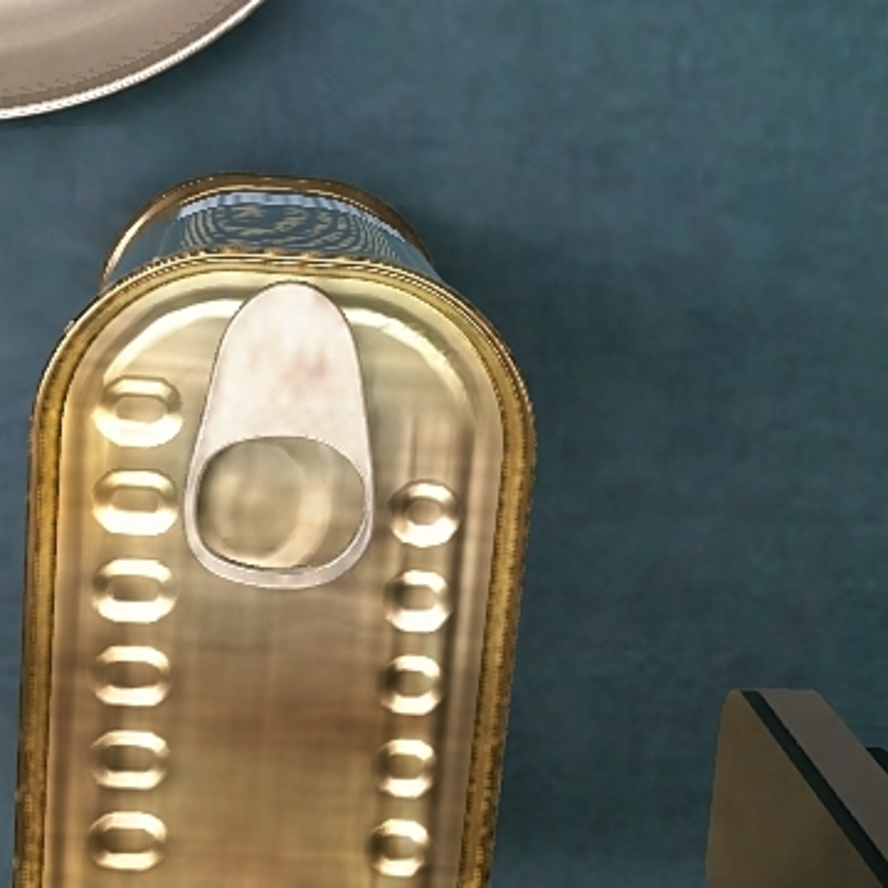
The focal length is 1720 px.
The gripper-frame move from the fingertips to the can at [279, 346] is 0.6 cm to the right, 3.0 cm up and 3.4 cm forward.
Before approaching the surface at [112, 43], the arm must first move 1.6 cm to the left and 5.8 cm up.
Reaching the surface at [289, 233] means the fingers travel 0.8 cm to the right, 3.9 cm up and 5.8 cm forward.
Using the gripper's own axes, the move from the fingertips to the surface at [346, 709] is 1.3 cm to the right, 1.2 cm down and 3.6 cm forward.
